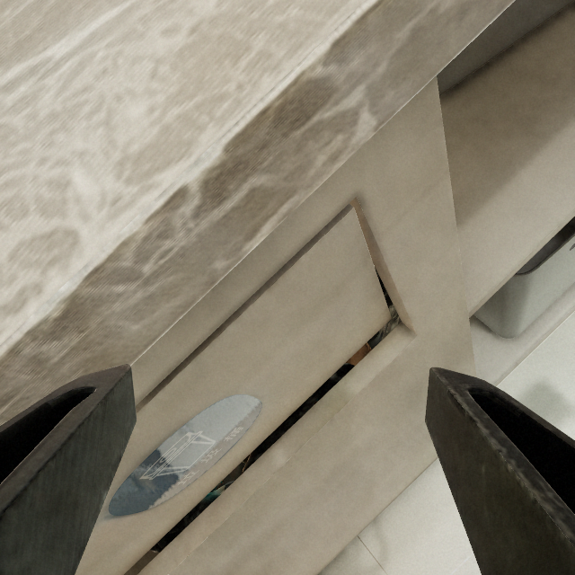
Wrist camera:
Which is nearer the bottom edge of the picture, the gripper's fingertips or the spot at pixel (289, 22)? The gripper's fingertips.
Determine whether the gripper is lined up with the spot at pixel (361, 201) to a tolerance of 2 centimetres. No.
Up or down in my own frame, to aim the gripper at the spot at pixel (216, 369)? Down.
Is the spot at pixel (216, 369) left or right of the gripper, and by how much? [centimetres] 3.1 centimetres left.
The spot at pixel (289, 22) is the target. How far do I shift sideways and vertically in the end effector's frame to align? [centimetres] 0.3 centimetres right / 6.4 centimetres up.
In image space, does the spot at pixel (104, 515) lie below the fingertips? Yes.
